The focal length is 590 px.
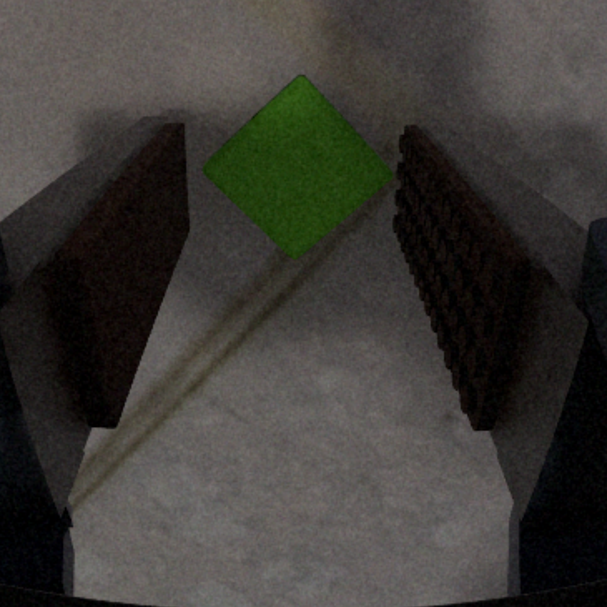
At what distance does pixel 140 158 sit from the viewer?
0.245 ft

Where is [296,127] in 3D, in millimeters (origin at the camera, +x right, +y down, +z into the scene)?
(-1, -31, 102)

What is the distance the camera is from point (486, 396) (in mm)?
57

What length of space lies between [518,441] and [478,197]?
28 mm

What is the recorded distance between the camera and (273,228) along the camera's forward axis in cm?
11.2

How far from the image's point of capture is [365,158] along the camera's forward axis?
10.5 centimetres

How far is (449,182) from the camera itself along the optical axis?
0.07m

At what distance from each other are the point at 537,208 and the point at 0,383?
53 millimetres

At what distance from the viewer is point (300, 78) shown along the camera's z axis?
9.8 cm

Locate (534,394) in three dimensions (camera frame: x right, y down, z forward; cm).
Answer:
(2.0, 0.8, 4.9)

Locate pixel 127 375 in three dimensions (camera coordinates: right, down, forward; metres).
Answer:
(-0.019, 0.008, 0.063)

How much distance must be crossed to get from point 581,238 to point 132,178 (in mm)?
50

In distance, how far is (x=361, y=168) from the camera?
10.6 centimetres

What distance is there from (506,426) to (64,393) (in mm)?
42

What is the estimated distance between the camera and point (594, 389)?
0.04m

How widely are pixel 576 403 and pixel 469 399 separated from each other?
17mm

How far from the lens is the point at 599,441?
4.4 centimetres
